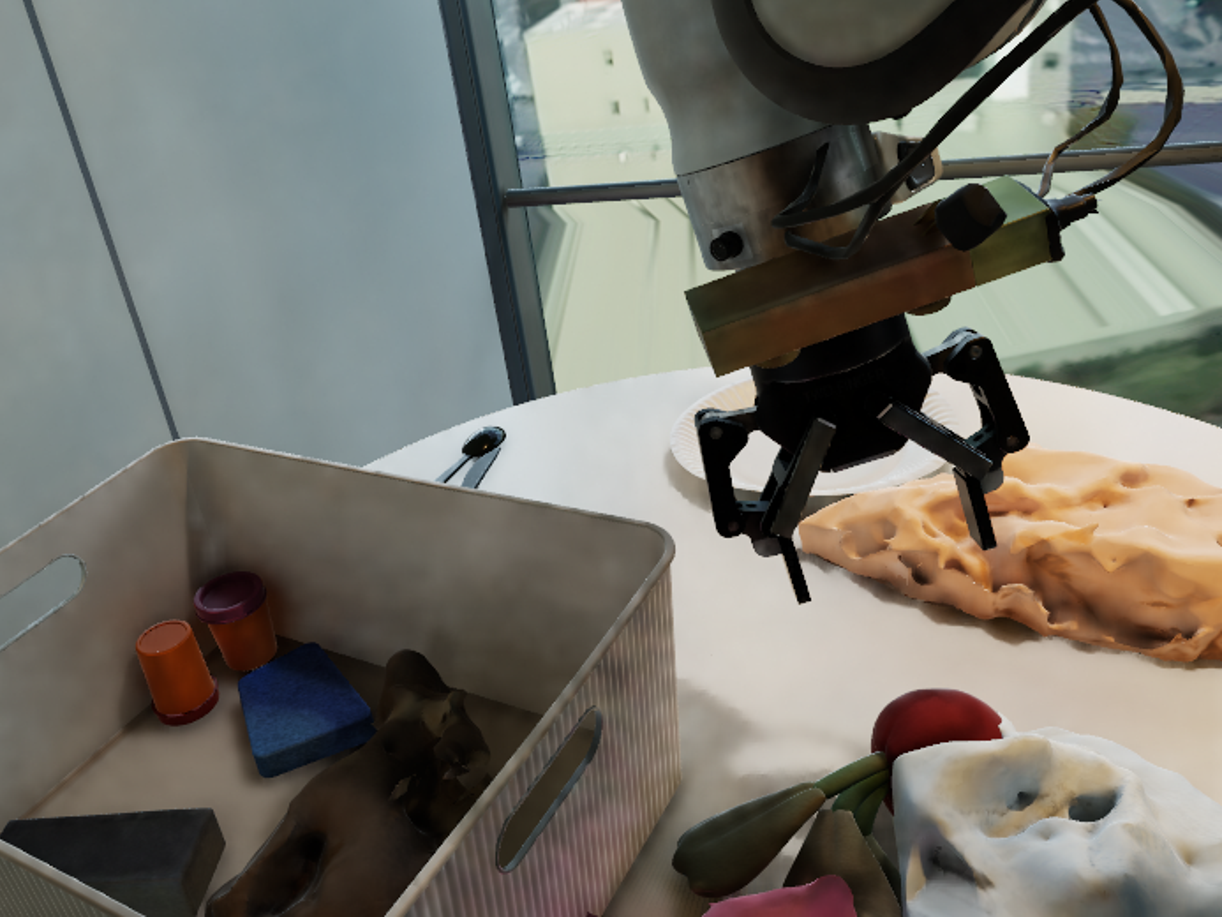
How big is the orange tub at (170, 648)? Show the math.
Actual size ≈ 6.1 cm
Opposite edges: (156, 624), (190, 710)
Size in the image = √((190 - 156)² + (710 - 624)²) = 92 px
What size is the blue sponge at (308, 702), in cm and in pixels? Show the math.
Actual size ≈ 6.8 cm
Opposite edges: (247, 726), (352, 686)
Size in the image = √((352 - 247)² + (726 - 686)²) = 112 px
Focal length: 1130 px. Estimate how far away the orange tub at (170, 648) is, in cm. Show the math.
Distance from the camera = focal length · actual size / size in the image = 1130 · 6.1 / 92 = 74.9 cm
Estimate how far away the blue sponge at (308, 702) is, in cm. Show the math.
Distance from the camera = focal length · actual size / size in the image = 1130 · 6.8 / 112 = 68.6 cm
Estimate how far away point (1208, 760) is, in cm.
59.6
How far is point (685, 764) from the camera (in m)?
0.649
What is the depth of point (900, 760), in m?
0.546
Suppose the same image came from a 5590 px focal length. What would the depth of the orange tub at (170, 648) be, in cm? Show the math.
Distance from the camera = focal length · actual size / size in the image = 5590 · 6.1 / 92 = 370.6 cm
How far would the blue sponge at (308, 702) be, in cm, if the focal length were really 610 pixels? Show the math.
Distance from the camera = focal length · actual size / size in the image = 610 · 6.8 / 112 = 37.0 cm
